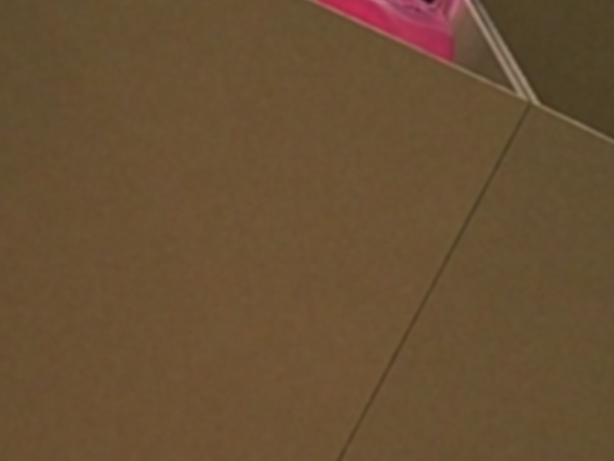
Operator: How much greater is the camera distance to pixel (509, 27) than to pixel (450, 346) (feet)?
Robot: 1.3
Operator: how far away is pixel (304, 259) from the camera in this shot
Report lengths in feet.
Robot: 5.2
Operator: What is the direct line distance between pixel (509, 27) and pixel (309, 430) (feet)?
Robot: 1.5
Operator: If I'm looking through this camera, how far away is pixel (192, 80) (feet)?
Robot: 5.1
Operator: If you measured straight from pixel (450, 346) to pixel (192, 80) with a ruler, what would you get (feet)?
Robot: 0.6
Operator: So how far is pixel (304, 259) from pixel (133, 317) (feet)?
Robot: 0.3
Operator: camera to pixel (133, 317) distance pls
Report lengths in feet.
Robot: 5.2
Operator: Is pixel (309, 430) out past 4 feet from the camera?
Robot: Yes
